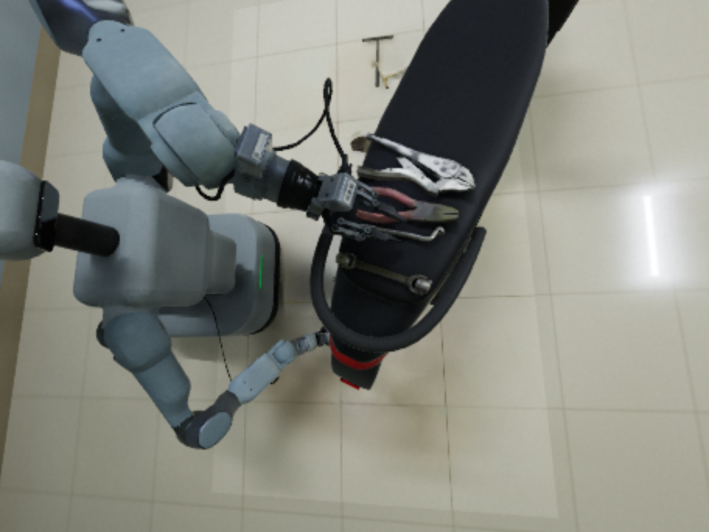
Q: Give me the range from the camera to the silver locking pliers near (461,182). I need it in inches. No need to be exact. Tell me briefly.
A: The camera is 17in from the silver locking pliers near (461,182).
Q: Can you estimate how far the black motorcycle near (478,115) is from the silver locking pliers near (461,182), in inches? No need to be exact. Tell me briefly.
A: Looks like 7in.
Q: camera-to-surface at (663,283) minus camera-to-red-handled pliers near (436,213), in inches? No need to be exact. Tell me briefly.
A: Depth difference is 24in.
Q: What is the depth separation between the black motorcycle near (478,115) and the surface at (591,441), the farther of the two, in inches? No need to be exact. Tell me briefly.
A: 20in.
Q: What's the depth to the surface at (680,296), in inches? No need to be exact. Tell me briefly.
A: 40in from the camera.
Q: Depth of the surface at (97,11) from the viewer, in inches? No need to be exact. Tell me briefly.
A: Around 16in.
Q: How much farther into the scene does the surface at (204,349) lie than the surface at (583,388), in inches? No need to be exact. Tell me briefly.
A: It's 15in deeper.
